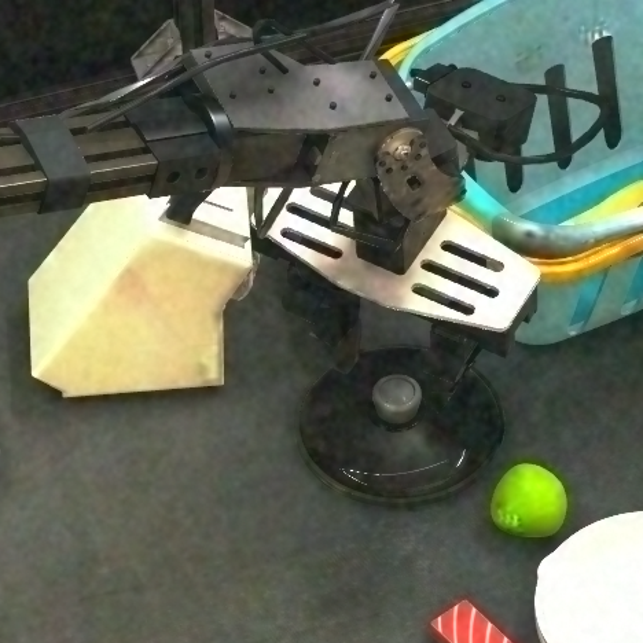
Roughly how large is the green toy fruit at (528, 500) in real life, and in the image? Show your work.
True span ≈ 3.9 cm
Endpoints: (494, 492), (565, 510)
Apparent span = √((565 - 494)² + (510 - 492)²) = 73 px
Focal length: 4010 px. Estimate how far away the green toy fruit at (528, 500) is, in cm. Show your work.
Depth = focal length · true span / apparent span = 4010 · 3.9 / 73 = 214.2 cm
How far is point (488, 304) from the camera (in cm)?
202.8
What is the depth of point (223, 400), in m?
2.227
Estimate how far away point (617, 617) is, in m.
2.106
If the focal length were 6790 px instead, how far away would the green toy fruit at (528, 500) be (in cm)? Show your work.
Depth = focal length · true span / apparent span = 6790 · 3.9 / 73 = 362.8 cm
